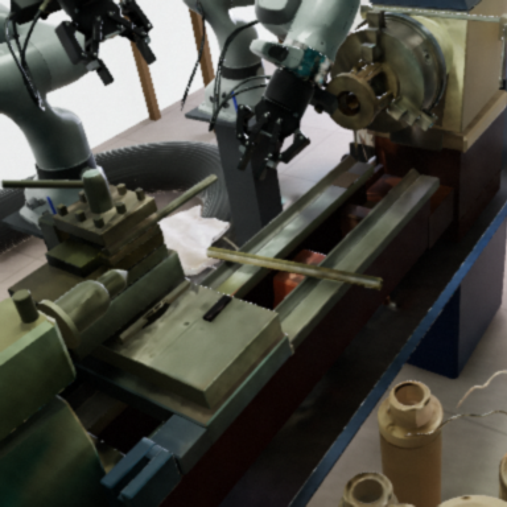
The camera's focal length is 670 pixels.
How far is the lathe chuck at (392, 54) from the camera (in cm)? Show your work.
True span ~ 26.2 cm
Endpoints: (375, 131), (402, 13)
Apparent span = sqrt((402 - 375)**2 + (131 - 13)**2) = 121 px
Depth = focal length * true span / apparent span = 670 * 26.2 / 121 = 145.1 cm
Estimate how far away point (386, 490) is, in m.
1.175
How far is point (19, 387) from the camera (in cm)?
78.9
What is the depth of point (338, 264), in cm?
135.5
